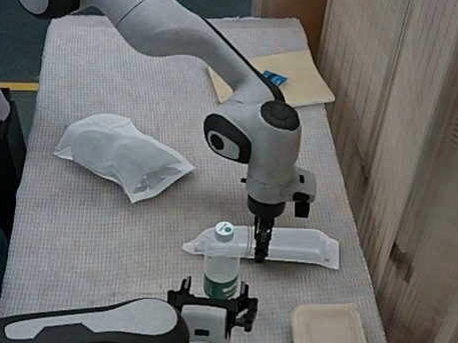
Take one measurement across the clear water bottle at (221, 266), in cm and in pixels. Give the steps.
True size ≈ 6.0 cm
Opposite edges: (204, 265), (238, 267)
Size in pixels = √((238 − 204)² + (267 − 265)²) = 34 px
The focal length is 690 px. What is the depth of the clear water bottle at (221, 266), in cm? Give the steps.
Depth = focal length × true size ÷ size in pixels = 690 × 6.0 ÷ 34 = 121.8 cm
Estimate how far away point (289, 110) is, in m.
1.183
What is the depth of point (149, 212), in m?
1.465
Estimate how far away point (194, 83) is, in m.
1.784
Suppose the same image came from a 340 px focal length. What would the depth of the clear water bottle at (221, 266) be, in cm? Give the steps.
Depth = focal length × true size ÷ size in pixels = 340 × 6.0 ÷ 34 = 60.0 cm
